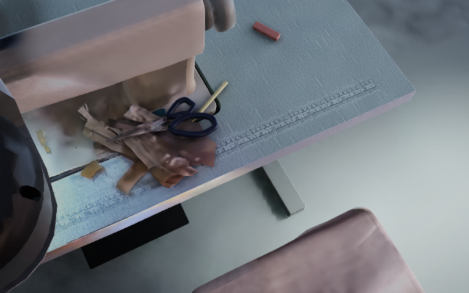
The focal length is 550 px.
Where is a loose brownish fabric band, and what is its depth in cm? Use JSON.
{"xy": [173, 162], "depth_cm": 92.3}
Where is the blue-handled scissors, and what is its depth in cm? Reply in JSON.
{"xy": [190, 115], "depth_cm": 95.8}
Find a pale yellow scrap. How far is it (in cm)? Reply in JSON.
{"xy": [43, 140], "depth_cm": 94.4}
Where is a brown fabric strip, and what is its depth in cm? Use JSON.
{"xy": [134, 171], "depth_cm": 92.6}
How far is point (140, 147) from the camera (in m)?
0.93
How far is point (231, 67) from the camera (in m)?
1.04
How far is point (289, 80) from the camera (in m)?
1.04
